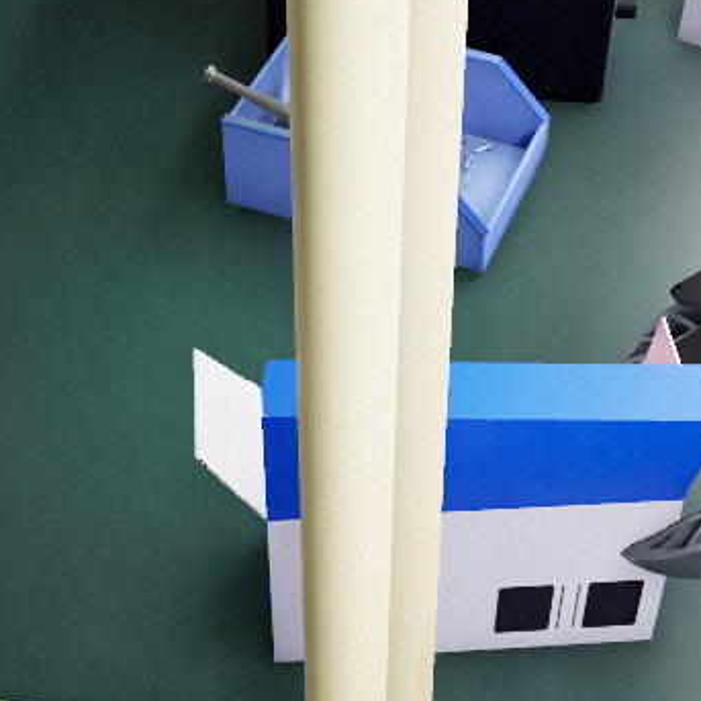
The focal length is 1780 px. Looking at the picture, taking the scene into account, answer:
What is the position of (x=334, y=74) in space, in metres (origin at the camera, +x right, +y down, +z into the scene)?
(-0.004, -0.062, 0.403)

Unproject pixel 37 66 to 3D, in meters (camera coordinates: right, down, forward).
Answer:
(-0.192, -0.174, 1.100)

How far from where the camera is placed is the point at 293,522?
72.2 cm

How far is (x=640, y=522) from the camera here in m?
0.738

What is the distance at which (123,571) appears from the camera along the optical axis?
828 millimetres

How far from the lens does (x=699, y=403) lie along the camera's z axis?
0.662 meters

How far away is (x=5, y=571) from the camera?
82.8 cm

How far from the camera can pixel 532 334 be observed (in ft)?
3.078

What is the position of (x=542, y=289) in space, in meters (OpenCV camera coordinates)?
(0.104, -0.033, 0.962)

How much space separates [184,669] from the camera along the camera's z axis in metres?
0.790

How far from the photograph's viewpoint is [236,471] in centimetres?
71.6

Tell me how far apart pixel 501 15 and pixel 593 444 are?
16.76 inches

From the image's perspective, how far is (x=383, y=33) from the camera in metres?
0.398

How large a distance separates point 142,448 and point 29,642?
0.124 metres
